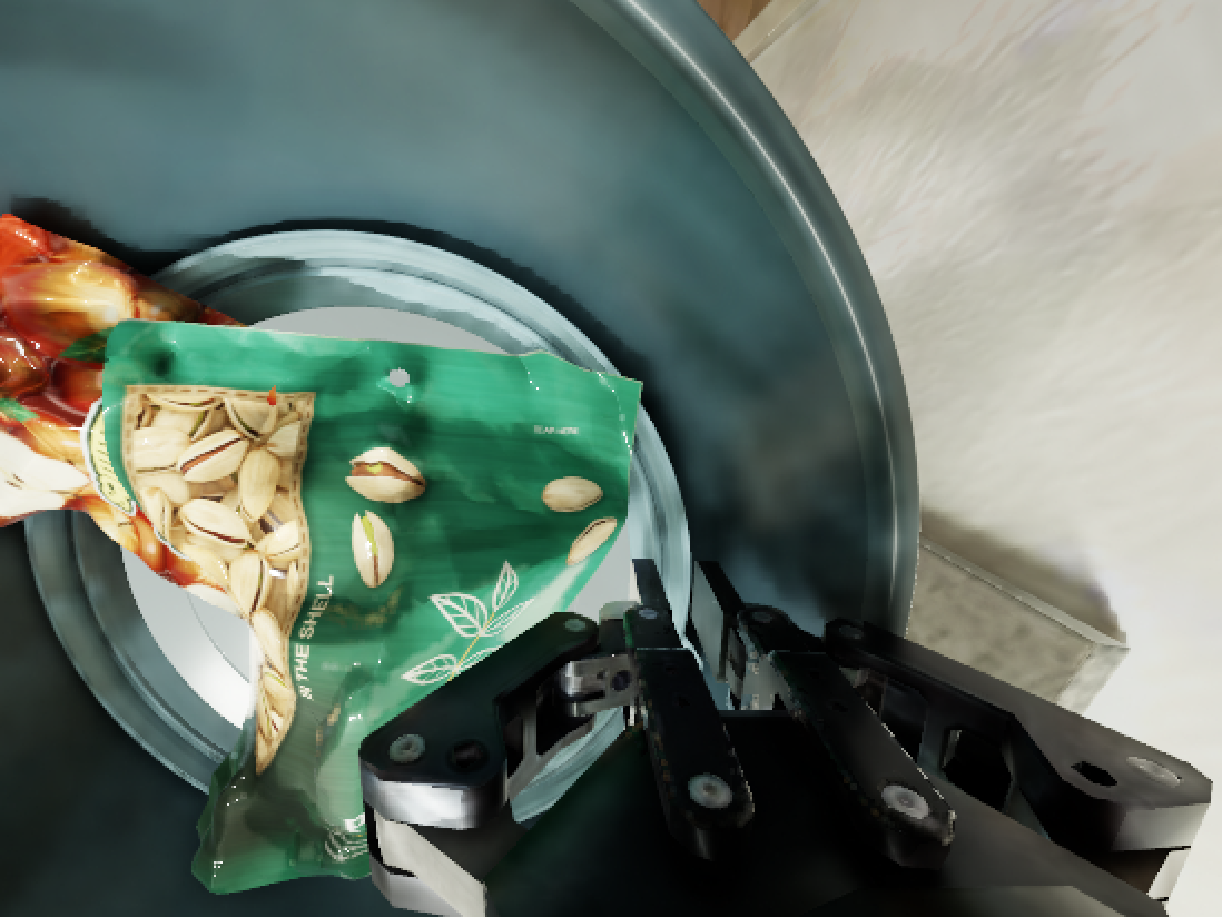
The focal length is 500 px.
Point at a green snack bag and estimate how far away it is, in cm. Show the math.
Pixel: (524, 484)
Opposite edges: (333, 874), (375, 338)
Size in the image = sqrt((375 - 333)^2 + (874 - 338)^2) = 538 px
True size: about 16.3 cm
Distance = focal length * true size / size in the image = 500 * 16.3 / 538 = 15.1 cm
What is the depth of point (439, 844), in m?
0.07
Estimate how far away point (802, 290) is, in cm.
9.5
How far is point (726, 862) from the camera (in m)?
0.06
